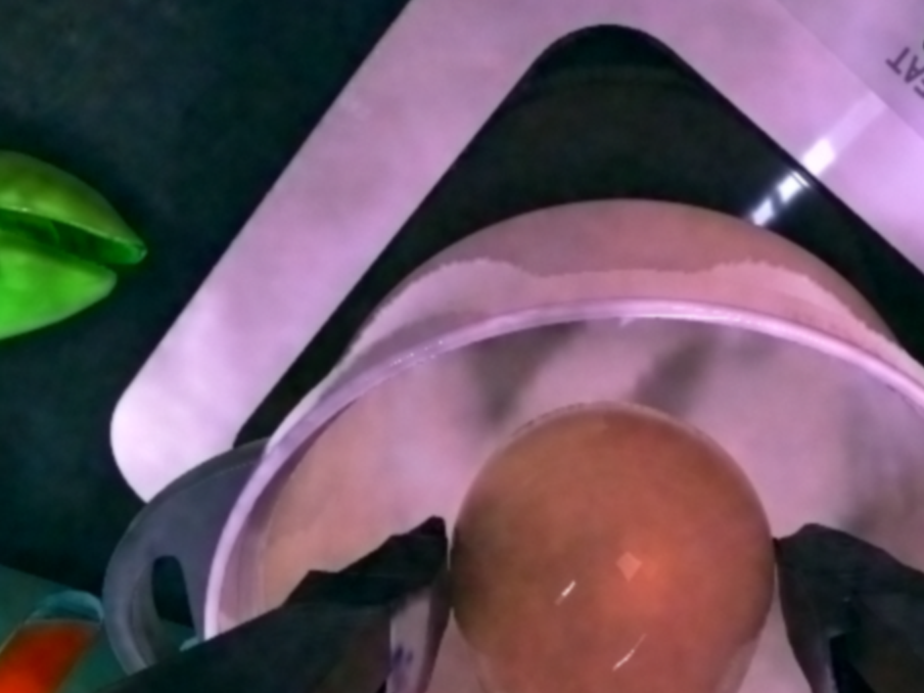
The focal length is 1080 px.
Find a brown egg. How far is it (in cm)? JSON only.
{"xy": [585, 538], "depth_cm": 12.8}
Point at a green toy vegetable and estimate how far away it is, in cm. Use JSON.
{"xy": [101, 223], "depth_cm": 19.9}
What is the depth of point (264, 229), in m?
0.178
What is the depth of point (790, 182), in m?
0.174
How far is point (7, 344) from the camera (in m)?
0.228
